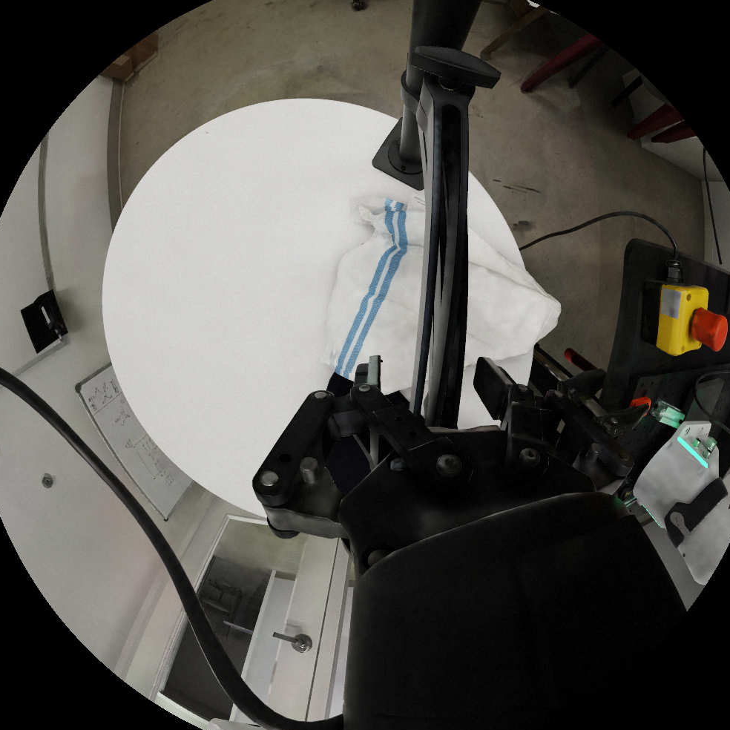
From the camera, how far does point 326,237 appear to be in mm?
339

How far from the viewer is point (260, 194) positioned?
31.6 centimetres

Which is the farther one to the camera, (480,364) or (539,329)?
(539,329)

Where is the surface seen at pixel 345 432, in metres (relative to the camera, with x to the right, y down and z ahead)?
(-0.009, 0.029, 0.117)

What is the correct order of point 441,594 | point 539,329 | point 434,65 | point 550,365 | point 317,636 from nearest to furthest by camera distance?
point 441,594
point 434,65
point 539,329
point 550,365
point 317,636

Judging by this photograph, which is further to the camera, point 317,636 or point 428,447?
point 317,636

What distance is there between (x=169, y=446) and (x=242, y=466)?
0.752 ft

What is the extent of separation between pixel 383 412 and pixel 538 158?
4.119 feet

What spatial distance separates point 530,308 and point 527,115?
3.552 feet

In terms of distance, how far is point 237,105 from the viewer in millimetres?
721

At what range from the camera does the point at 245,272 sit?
367mm

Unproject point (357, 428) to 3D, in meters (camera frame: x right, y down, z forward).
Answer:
(-0.003, 0.028, 0.118)

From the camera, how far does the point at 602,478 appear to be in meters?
0.067

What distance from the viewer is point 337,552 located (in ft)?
3.711

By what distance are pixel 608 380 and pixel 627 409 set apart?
0.047 meters

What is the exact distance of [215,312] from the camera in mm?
398

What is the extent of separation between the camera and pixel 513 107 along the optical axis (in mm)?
638
